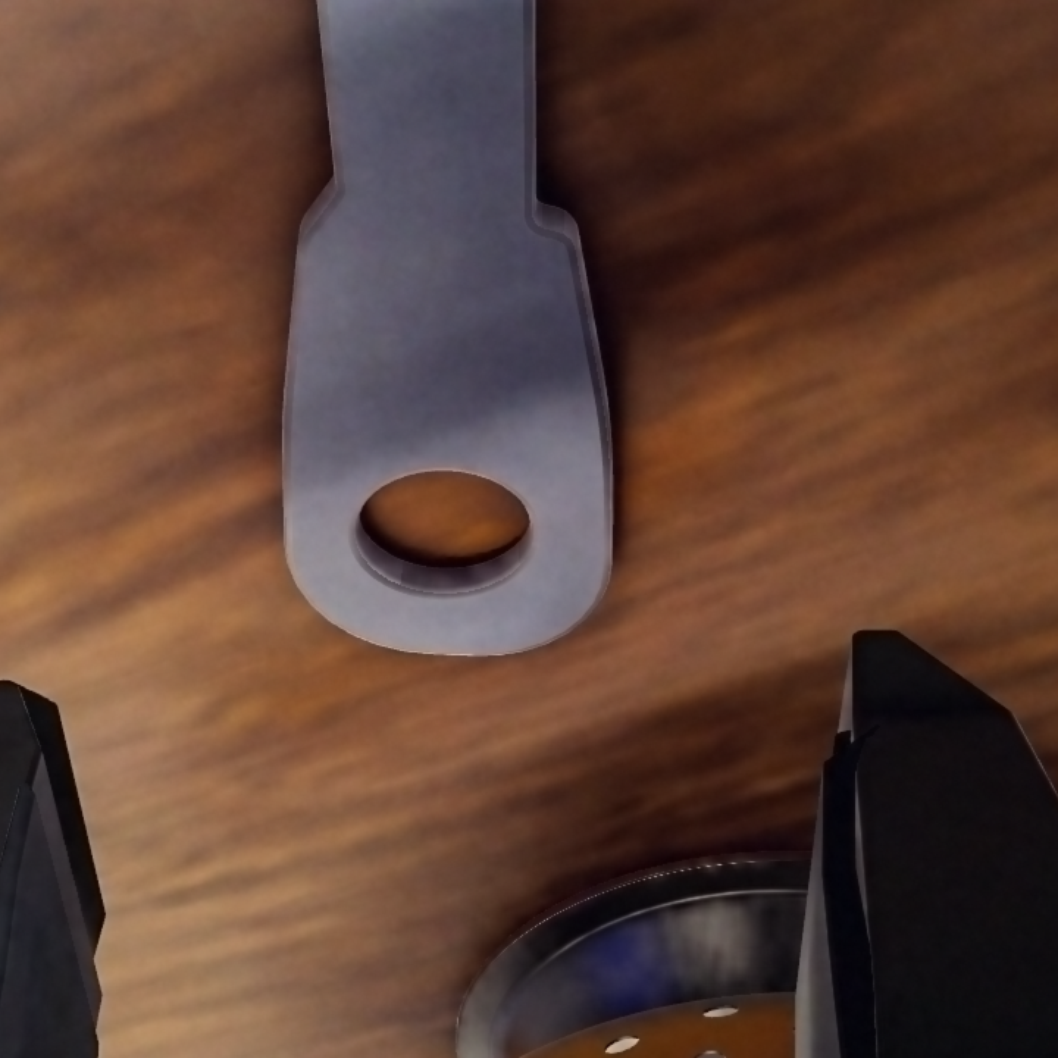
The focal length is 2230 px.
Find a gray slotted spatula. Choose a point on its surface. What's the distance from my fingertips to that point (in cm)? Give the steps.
Where the fingertips would meet: at (451, 786), depth ≈ 12.7 cm
Gray slotted spatula: at (453, 228), depth ≈ 14.0 cm
Ahead = object depth − fingertip depth = 14.0 − 12.7 = 1.3 cm
Right of the fingertips ≈ -0.1 cm
Down from the fingertips ≈ -3.4 cm
Straight-line distance = √(ahead² + right² + down²) = √(1.3² + (-0.1)² + (-3.4)²) = 3.6 cm
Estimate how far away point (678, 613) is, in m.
0.170
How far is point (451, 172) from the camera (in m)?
0.137
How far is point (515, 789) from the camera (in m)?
0.185
